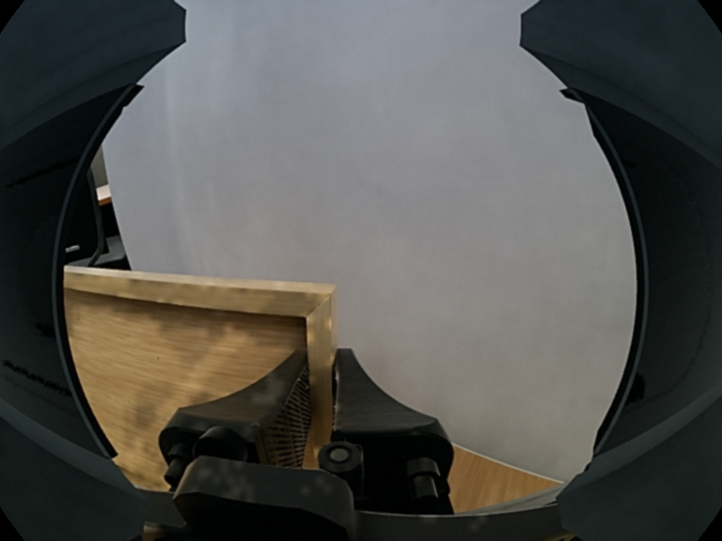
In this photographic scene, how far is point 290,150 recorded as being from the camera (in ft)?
0.555

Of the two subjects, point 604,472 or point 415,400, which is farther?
point 415,400

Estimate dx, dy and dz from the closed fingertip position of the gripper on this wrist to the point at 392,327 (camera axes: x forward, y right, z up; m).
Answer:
(0.060, 0.034, 0.005)

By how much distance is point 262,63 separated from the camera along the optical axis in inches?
6.01

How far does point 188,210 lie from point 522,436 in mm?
381

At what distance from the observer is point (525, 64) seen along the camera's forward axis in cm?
8.3

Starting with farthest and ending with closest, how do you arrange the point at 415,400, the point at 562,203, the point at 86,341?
the point at 415,400 → the point at 86,341 → the point at 562,203

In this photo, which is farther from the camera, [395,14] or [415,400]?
[415,400]

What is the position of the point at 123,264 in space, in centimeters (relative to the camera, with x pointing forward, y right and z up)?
(105.8, -108.4, 2.8)

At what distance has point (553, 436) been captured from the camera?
138 mm

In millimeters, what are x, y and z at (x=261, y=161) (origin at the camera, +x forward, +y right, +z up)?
(188, -68, 76)

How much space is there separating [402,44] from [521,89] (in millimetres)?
56

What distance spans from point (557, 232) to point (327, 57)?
5.51 inches

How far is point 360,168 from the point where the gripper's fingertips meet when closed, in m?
0.098

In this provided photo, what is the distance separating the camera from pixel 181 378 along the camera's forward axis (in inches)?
4.84

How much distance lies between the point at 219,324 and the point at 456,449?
0.603ft

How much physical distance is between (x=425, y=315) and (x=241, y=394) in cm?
11.4

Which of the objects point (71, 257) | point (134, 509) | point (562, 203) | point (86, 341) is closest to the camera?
point (134, 509)

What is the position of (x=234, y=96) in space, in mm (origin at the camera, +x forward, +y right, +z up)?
(179, -93, 128)

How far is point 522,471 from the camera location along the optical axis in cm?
15.9

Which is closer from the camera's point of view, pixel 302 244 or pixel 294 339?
pixel 294 339

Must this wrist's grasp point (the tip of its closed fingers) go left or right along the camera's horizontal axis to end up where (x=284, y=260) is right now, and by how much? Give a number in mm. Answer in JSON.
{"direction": "left", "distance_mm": 42}

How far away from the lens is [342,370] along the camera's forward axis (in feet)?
0.300

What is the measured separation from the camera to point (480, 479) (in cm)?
16.0

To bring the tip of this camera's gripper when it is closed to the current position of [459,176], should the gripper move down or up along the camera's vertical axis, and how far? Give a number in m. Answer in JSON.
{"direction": "up", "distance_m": 0.081}

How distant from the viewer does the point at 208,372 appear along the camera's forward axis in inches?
4.81

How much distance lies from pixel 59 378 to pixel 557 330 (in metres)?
0.156
